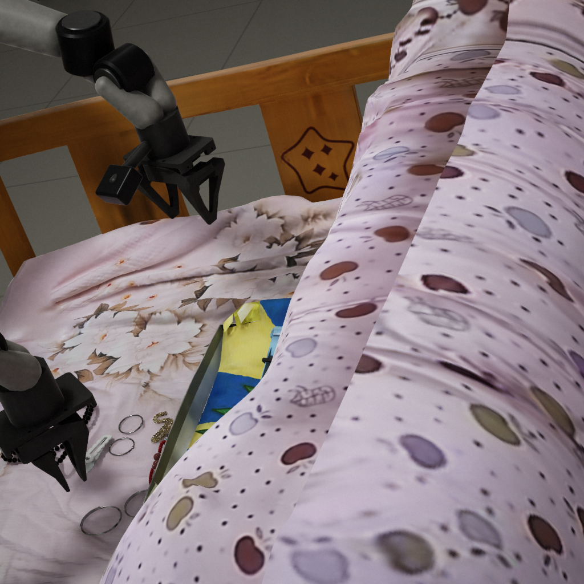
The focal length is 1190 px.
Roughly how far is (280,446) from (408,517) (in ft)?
0.309

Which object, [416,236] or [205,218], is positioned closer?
[416,236]

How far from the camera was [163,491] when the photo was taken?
2.470ft

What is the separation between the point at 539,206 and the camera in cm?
90.8

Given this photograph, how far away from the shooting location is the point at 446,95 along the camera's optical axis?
3.327 feet

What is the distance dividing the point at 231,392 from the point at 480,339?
641mm

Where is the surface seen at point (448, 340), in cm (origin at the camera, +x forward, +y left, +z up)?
(79.4, -10.4, -3.2)

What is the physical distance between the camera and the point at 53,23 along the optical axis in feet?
4.635

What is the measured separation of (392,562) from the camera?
0.668 m

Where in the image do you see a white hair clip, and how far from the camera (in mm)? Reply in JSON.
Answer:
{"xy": [96, 454], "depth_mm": 1361}

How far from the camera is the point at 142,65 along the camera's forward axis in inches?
54.77

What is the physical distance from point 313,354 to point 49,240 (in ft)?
7.599

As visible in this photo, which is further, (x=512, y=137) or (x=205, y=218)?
(x=205, y=218)

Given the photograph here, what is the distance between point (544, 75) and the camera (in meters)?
1.034

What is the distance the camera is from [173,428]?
1.323 meters

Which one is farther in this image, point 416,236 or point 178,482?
point 416,236

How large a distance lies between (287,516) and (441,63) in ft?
1.741

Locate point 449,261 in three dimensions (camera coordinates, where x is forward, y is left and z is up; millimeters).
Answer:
(850, -112, 22)
